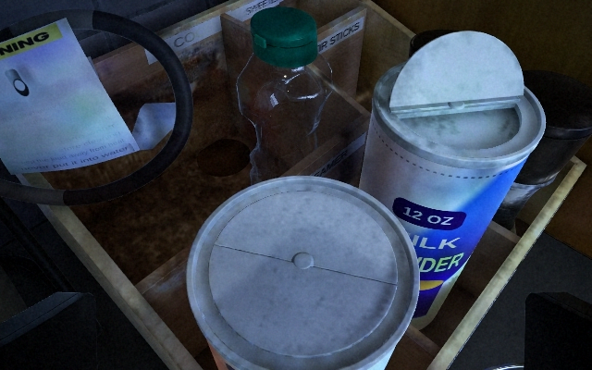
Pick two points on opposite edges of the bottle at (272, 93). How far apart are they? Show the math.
Physical span ≈ 6.0 cm
Endpoints: (238, 99), (332, 85)
Span in pixels = √((332 - 238)² + (99 - 85)²) = 95 px
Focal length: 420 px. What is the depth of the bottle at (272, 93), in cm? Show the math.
Distance = focal length × physical span / span in pixels = 420 × 6.0 / 95 = 26.5 cm
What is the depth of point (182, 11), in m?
0.373
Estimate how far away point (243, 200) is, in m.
0.162
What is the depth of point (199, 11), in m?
0.386
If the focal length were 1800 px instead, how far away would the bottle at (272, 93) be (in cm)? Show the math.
Distance = focal length × physical span / span in pixels = 1800 × 6.0 / 95 = 113.7 cm
